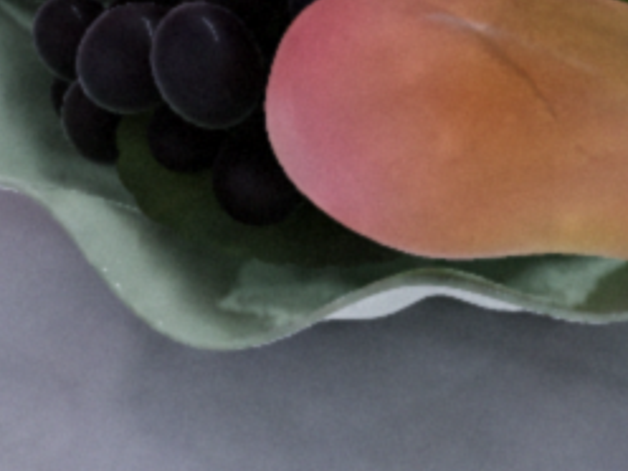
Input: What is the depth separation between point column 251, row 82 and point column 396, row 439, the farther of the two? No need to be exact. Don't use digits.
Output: Four centimetres.
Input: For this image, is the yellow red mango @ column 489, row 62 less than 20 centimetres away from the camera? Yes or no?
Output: Yes.
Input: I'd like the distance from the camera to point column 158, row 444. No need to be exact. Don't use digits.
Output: Twenty-three centimetres.
